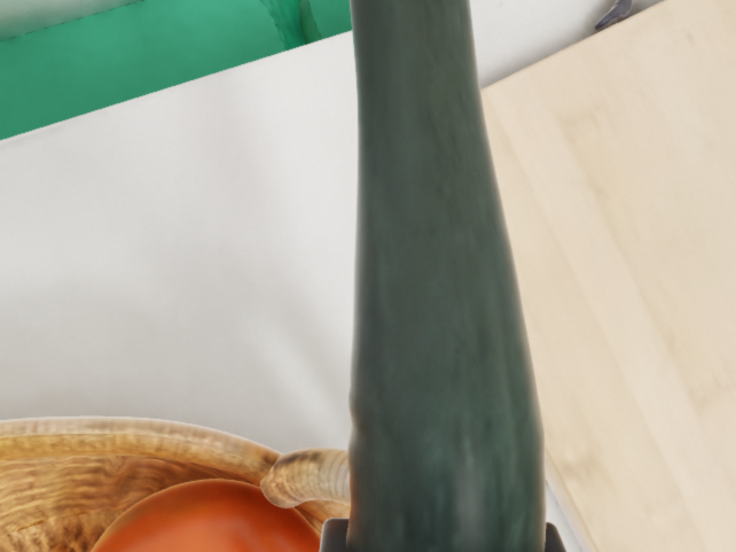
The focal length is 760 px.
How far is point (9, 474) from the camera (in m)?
0.269
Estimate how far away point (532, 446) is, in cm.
12.5
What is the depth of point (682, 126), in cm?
33.4
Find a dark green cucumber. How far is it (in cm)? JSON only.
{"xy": [421, 266], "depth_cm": 12.0}
